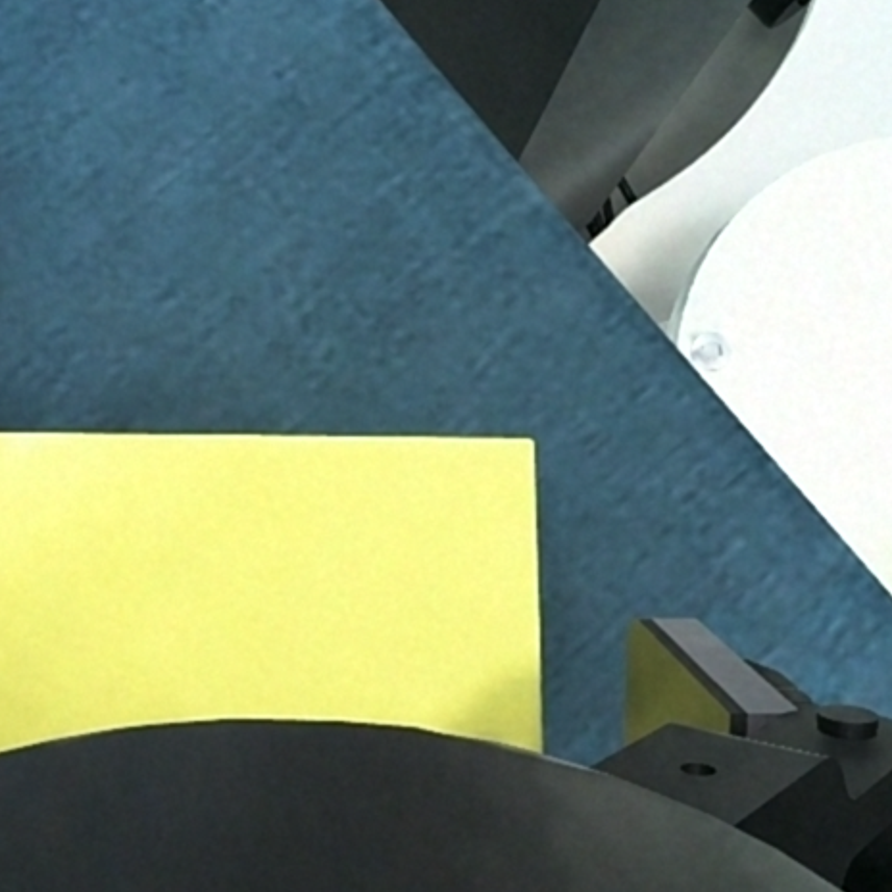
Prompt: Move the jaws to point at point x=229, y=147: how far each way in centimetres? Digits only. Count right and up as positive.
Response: (-0.4, 6.9)

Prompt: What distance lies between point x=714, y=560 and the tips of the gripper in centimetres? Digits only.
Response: 11.0

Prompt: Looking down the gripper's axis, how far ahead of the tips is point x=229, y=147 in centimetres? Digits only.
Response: 10.0

